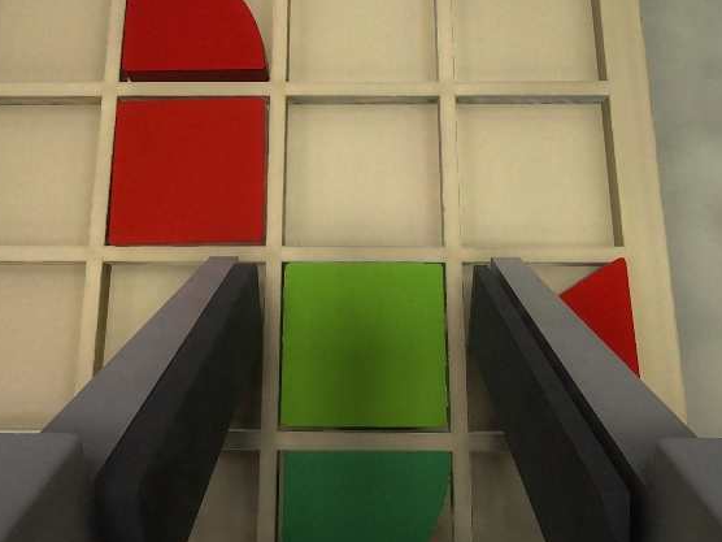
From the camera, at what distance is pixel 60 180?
9.4 cm

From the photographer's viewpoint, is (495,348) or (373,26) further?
(373,26)

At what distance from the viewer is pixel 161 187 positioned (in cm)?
8.8

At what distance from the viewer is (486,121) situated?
3.75 inches

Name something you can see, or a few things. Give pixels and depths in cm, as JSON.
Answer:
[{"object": "dark green quarter circle", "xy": [361, 528], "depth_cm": 7.9}, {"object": "red square", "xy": [204, 176], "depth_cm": 8.8}]

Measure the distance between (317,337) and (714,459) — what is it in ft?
0.19

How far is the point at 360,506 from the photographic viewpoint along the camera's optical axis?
0.08 meters

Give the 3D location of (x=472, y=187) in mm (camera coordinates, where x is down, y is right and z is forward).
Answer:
(-14, 19, 93)

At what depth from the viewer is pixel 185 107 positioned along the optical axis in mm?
91

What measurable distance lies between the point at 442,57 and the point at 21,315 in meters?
0.08

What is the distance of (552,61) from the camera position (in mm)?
97

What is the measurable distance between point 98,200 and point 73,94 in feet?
0.07

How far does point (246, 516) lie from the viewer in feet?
0.27

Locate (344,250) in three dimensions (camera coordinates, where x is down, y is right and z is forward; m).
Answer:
(-0.003, -0.003, 0.088)

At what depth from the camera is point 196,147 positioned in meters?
0.09

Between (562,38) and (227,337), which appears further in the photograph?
(562,38)

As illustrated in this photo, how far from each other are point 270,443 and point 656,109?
0.09 m
